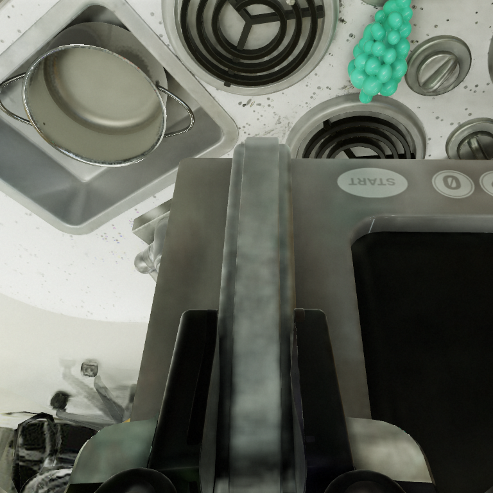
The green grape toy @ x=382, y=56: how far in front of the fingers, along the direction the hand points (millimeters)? Looks like 324 millimeters.
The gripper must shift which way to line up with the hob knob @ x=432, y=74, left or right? Right, I think.
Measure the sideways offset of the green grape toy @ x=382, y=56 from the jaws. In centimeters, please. Approximately 8.9 centimeters right.
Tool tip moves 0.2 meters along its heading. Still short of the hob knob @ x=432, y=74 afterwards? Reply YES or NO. YES
